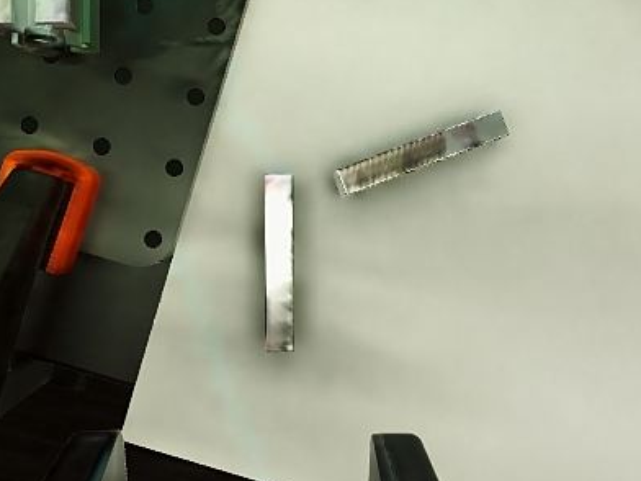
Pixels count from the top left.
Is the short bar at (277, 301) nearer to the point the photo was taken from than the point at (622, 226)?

yes

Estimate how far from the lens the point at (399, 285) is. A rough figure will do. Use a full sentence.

Measured from the camera, the point at (399, 285) is 0.16 meters away.

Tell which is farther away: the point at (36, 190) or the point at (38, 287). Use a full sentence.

Out of the point at (36, 190) and the point at (38, 287), the one further from the camera is the point at (38, 287).

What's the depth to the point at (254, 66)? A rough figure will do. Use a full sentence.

The scene depth at the point at (254, 66) is 0.16 meters.

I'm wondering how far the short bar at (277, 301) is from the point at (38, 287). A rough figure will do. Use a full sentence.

The real-world distance between the point at (38, 287) and the short bar at (277, 301) is approximately 0.09 meters.

